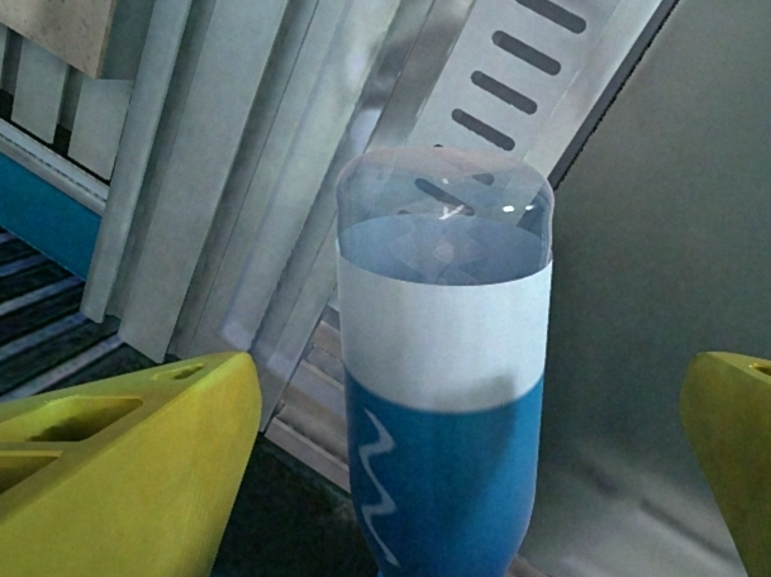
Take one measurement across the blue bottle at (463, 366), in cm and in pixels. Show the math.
Physical size ≈ 4.3 cm
Endpoints: (343, 366), (544, 366)
Size in pixels = 544 − 343 = 201 px
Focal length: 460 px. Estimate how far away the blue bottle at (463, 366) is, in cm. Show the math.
Depth = focal length × physical size / size in pixels = 460 × 4.3 / 201 = 9.8 cm
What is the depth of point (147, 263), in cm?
16.9
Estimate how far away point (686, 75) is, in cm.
10.6
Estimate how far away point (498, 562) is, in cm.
10.5
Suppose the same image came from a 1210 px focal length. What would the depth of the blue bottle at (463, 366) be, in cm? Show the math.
Depth = focal length × physical size / size in pixels = 1210 × 4.3 / 201 = 25.9 cm
